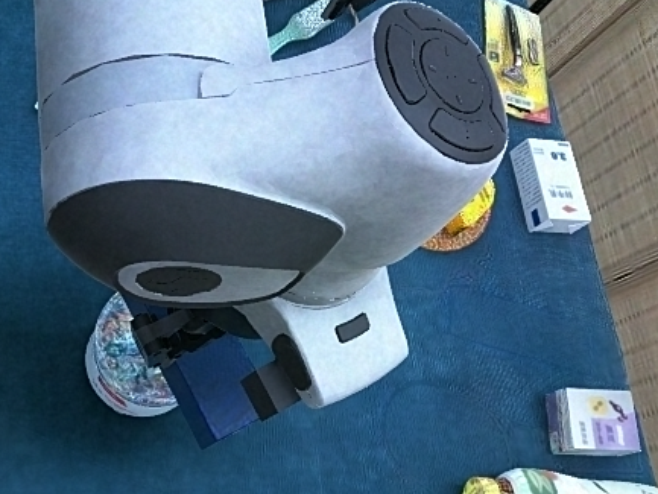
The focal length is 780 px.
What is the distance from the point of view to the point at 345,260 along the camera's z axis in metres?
0.337

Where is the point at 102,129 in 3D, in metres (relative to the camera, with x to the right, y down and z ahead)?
(-0.078, -0.040, 0.268)

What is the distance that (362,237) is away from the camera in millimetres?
318

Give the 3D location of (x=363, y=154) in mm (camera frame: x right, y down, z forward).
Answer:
(12, -33, 277)

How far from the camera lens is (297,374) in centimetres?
39.7

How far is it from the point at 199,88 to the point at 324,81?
44mm

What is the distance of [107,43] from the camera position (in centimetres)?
27.9

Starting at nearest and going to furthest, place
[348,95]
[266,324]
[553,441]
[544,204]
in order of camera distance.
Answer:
1. [348,95]
2. [266,324]
3. [553,441]
4. [544,204]

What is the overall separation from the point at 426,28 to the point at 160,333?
0.255 m

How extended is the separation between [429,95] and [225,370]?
1.091ft

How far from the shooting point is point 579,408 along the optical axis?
80.4 centimetres

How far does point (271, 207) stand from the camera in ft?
0.923

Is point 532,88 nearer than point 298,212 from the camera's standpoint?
No

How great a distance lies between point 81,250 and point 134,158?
44mm

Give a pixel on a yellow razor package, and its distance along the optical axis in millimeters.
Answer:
(505, 40), 1032 millimeters

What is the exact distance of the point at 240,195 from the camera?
0.900 feet

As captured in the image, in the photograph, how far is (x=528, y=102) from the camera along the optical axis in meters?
1.003

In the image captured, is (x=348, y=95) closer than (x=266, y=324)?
Yes
